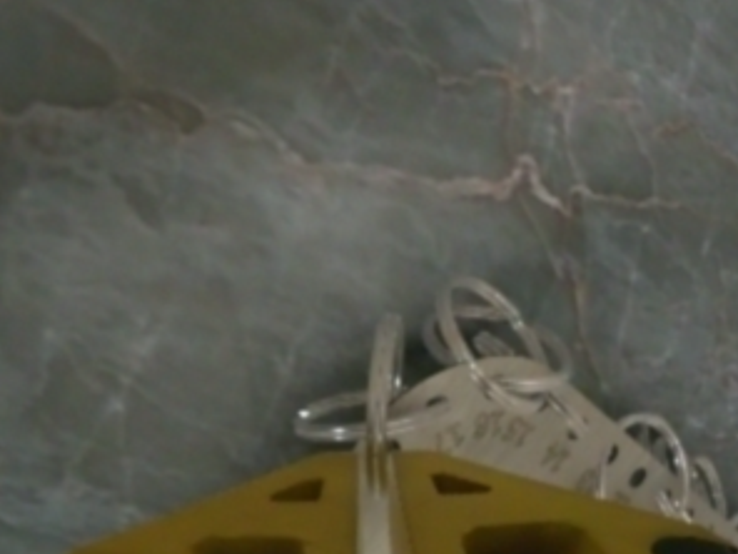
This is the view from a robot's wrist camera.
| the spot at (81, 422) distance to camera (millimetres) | 117 |
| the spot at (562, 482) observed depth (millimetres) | 123 |
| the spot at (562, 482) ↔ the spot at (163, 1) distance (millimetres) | 94 |
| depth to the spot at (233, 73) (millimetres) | 118 |
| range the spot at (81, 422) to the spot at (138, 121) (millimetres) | 45 |
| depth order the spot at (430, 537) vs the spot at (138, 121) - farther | spot at (138, 121) |
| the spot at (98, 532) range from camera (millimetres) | 120 |
